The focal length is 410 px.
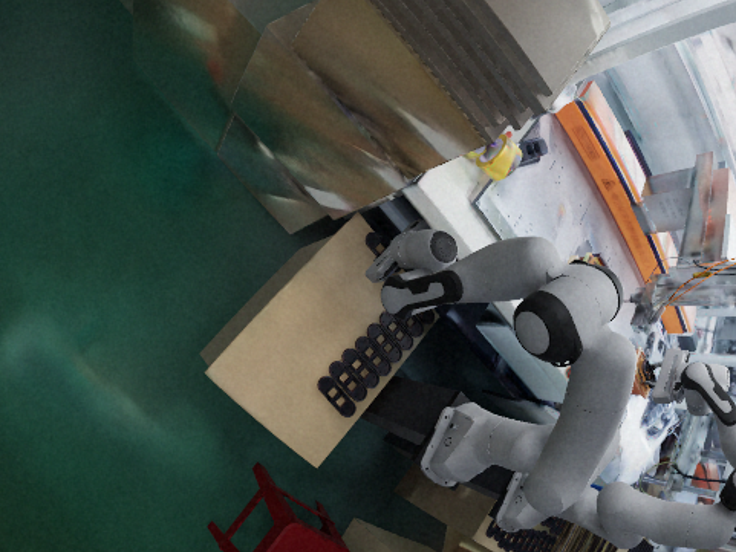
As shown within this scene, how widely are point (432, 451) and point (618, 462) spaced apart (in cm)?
91.7

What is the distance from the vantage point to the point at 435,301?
776mm

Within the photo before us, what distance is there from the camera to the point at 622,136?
1.075 metres

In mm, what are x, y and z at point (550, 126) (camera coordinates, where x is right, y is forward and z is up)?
(529, 1081, 448)

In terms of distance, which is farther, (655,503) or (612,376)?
(655,503)

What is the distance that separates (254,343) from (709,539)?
1.169 meters

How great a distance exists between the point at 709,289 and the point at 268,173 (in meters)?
1.270

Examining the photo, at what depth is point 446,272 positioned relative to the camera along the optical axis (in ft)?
2.435

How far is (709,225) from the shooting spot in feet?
2.636

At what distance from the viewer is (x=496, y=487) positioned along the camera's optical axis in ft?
3.514

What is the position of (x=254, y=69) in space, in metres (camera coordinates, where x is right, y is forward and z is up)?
(-0.269, 0.853, 0.476)

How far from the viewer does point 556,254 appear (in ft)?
2.018

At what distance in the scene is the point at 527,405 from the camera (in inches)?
56.01

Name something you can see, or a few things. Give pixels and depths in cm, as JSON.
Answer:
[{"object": "carton", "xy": [427, 139], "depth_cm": 71.7}, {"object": "large boxes", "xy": [285, 164], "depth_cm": 111.0}, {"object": "long orange block", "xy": [586, 110], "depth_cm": 101.8}, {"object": "metallic grey beam", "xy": [698, 199], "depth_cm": 88.4}]

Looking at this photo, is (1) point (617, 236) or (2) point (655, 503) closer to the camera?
(2) point (655, 503)

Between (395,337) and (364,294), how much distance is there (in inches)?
6.04

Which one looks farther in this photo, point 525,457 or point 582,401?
point 525,457

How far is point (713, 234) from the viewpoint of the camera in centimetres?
77.3
